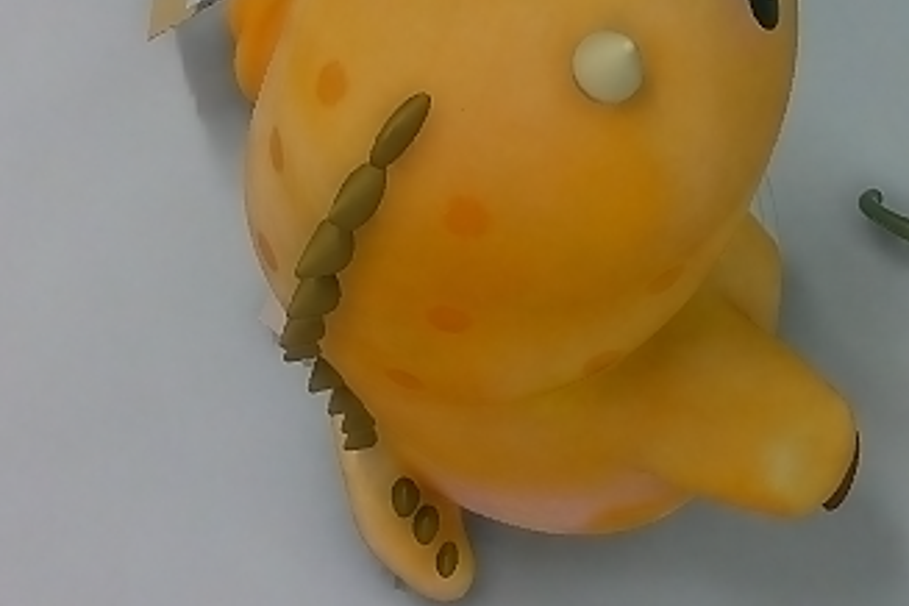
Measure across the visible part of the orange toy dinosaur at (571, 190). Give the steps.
Physical span: about 12.5 cm
Edge pixels: (261, 264), (775, 143)
Apparent span = sqrt((775 - 261)^2 + (264 - 143)^2) = 528 px
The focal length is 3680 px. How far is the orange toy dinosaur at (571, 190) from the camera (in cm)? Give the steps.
Depth = focal length * physical span / apparent span = 3680 * 12.5 / 528 = 87.1 cm
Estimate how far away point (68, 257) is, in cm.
100.5
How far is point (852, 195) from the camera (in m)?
1.03
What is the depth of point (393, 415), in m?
0.90
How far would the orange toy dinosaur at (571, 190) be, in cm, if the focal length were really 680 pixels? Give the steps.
Depth = focal length * physical span / apparent span = 680 * 12.5 / 528 = 16.1 cm
